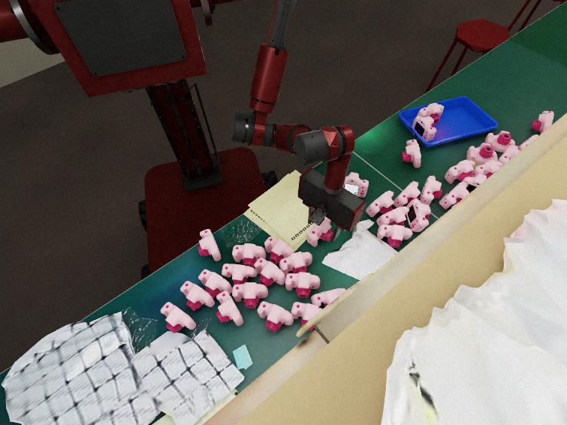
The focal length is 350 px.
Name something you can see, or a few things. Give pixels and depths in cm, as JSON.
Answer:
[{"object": "blue tray", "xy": [465, 117], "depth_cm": 117.8}]

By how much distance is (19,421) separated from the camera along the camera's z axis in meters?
0.720

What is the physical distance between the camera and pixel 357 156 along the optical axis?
1.109 m

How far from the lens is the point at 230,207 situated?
153.4cm

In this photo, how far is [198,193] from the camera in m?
1.585

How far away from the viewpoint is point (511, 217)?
42.5cm

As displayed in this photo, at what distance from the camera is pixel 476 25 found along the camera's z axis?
200.7 centimetres

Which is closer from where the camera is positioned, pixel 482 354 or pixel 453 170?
pixel 482 354

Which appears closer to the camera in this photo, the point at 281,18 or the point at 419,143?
the point at 281,18

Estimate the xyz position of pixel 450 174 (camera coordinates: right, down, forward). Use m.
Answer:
(0.484, -0.109, 1.005)

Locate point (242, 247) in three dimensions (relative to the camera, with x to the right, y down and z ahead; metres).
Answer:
(-0.103, 0.089, 0.885)

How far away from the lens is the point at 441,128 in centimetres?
115.7

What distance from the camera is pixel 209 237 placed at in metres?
0.899

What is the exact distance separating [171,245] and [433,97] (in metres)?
1.158

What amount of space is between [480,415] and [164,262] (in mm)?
1320

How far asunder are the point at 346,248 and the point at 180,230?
823mm

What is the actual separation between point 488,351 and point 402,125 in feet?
3.377

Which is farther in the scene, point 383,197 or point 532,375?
point 383,197
